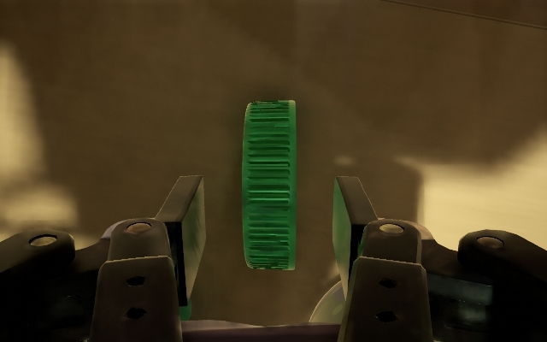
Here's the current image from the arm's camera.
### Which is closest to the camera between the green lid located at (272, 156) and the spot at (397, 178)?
green lid located at (272, 156)

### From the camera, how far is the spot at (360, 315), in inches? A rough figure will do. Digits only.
3

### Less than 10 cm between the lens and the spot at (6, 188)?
no

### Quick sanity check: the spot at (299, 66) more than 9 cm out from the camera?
yes

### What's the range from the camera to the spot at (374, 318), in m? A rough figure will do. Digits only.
0.07

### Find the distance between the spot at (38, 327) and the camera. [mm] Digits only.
101

